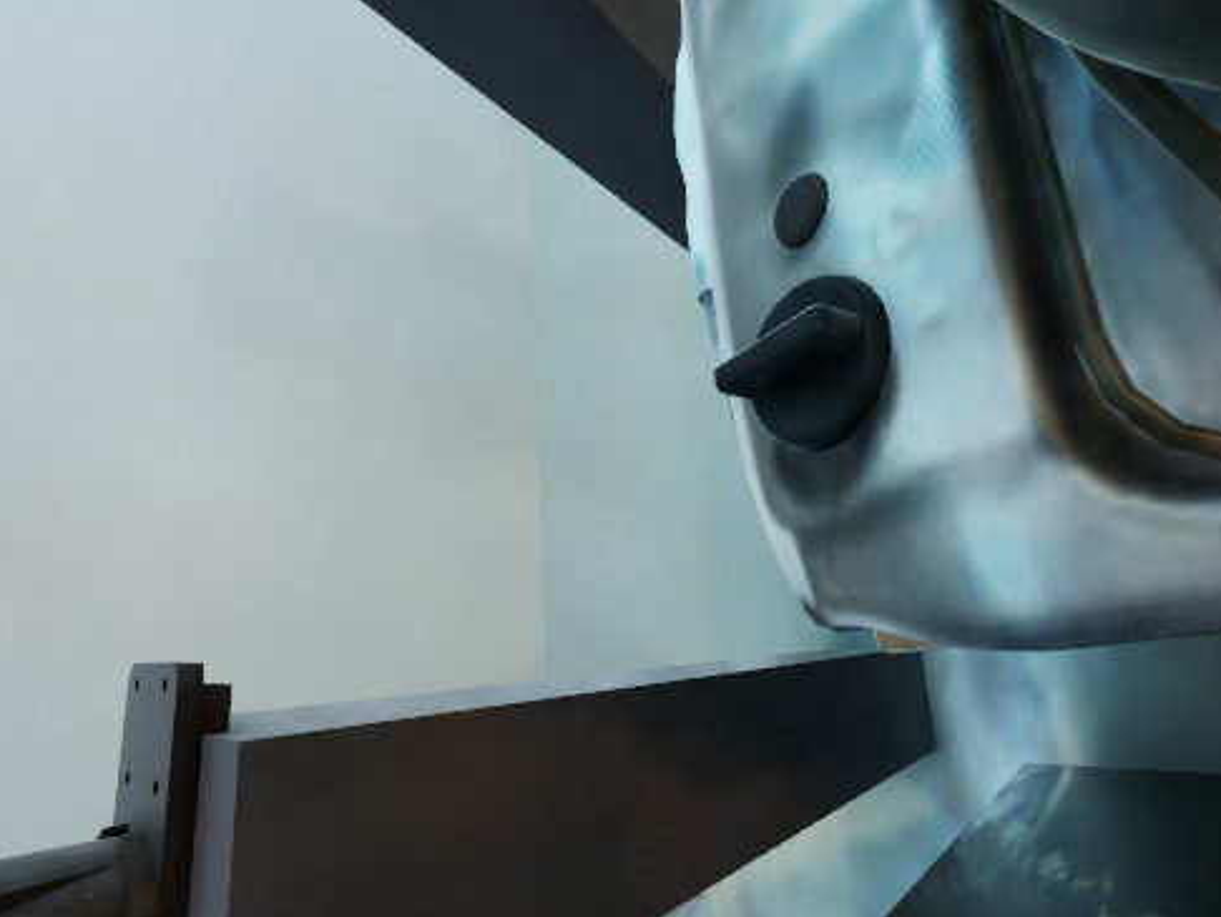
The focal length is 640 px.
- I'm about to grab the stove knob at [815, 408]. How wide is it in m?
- 0.044 m
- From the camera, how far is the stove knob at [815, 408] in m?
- 0.162 m
